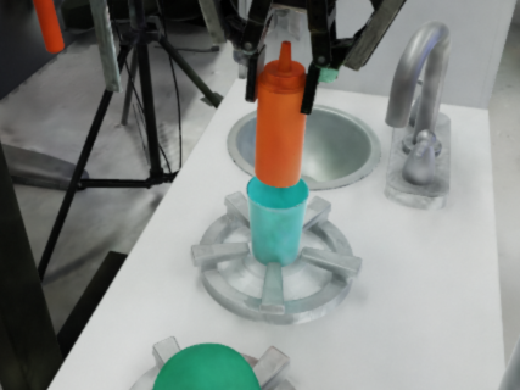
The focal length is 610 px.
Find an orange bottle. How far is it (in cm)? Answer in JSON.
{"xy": [285, 144], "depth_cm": 43.1}
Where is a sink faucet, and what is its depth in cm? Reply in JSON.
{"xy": [430, 39], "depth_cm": 50.1}
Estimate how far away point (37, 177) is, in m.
1.35
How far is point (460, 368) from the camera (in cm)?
42.9
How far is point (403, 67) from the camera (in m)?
0.50
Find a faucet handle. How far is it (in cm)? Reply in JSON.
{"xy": [418, 163], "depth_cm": 56.3}
